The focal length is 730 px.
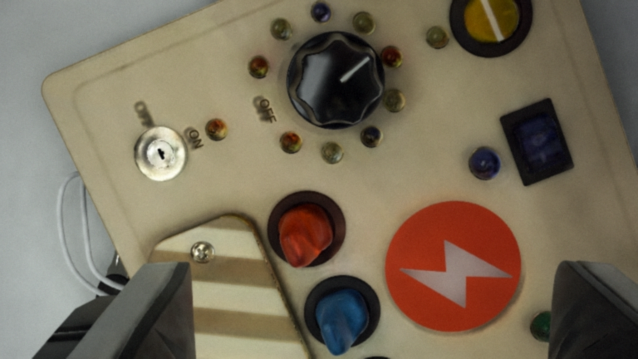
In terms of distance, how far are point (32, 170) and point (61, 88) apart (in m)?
0.05

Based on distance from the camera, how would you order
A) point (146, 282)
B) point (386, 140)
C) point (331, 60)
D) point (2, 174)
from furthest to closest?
point (2, 174) > point (386, 140) > point (331, 60) > point (146, 282)

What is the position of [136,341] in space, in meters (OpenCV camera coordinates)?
(-0.019, 0.017, 0.075)

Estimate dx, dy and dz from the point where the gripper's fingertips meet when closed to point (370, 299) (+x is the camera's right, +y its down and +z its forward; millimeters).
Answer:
(7, 14, 106)

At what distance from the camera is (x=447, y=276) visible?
0.709 ft

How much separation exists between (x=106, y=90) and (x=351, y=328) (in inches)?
3.83

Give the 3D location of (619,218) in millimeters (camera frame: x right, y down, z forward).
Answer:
(88, 12, 213)

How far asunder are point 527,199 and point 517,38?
0.05m

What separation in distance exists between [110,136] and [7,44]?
57 mm

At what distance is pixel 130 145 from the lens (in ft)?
0.68

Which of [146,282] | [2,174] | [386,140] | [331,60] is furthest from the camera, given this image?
[2,174]

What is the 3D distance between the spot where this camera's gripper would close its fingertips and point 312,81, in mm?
92

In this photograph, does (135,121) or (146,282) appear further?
(135,121)

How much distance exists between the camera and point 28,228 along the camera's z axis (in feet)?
0.80

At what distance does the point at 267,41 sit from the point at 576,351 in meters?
0.13

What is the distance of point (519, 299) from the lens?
0.22 m

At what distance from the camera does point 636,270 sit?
0.22m

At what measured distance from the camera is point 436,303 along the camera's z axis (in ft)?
0.71

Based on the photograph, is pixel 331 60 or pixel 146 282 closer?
pixel 146 282

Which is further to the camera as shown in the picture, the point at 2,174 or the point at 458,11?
the point at 2,174

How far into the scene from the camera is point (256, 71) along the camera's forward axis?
0.20 meters

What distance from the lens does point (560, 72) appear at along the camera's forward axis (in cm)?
20.6

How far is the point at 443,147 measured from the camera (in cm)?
20.9

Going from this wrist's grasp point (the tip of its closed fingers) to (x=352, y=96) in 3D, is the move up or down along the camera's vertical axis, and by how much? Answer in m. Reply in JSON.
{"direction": "up", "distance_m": 0.043}

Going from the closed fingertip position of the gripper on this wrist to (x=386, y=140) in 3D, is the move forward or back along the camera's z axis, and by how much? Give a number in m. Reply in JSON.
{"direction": "forward", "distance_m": 0.098}

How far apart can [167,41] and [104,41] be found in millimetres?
41

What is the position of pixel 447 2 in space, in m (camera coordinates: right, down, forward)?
(0.036, -0.049, 0.202)
